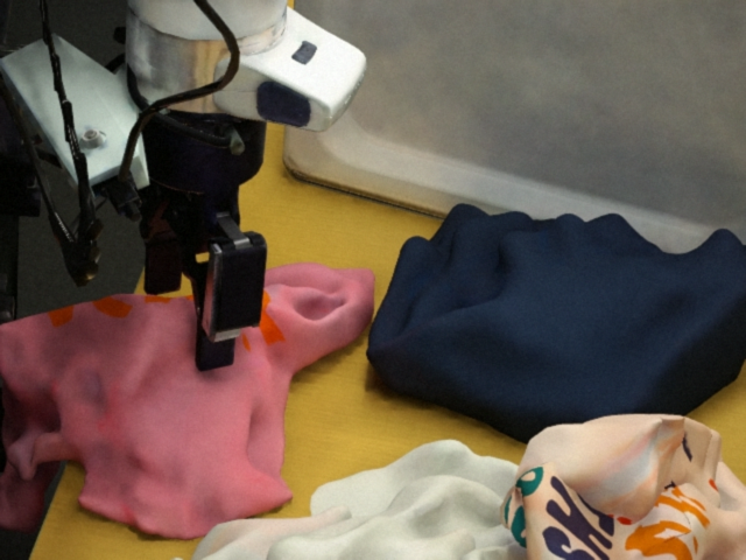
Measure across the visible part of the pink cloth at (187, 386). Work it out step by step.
Actual span ≈ 14.6 cm
Edge pixels: (187, 296), (187, 540)
Apparent span = 540 − 296 = 244 px
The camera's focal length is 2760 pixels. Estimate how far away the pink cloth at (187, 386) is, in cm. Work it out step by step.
Distance from the camera = focal length × actual span ÷ apparent span = 2760 × 14.6 ÷ 244 = 165.1 cm
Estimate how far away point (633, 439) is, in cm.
148.1
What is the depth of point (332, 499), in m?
1.595
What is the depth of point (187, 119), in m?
1.515
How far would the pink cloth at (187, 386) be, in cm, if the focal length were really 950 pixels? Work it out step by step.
Distance from the camera = focal length × actual span ÷ apparent span = 950 × 14.6 ÷ 244 = 56.8 cm
